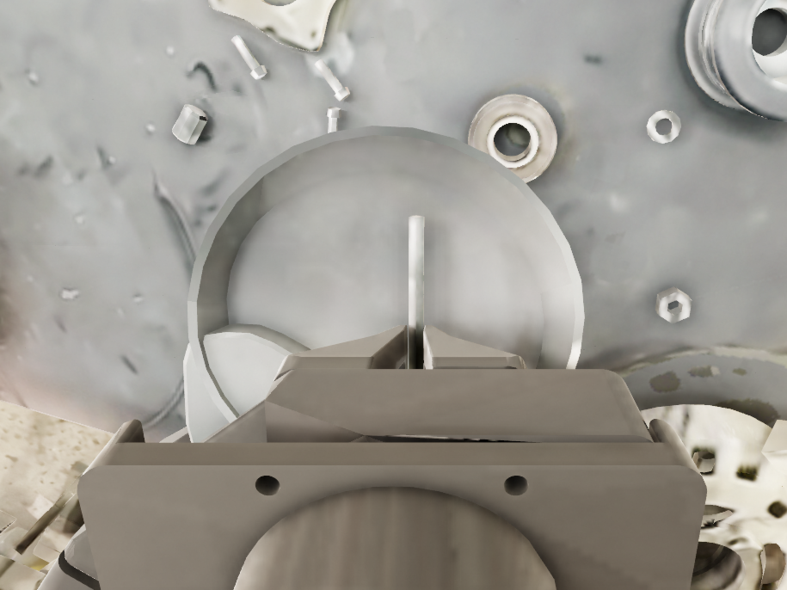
1. Figure out whether the short faceted cylinder lies left or right of the hand.
Left
2. Tell me the sideways offset of the brown bearing relative to the end effector.
33 millimeters right
3. How far does the hand have to reach forward to get level with the silver nut located at (673,296)?
63 millimeters
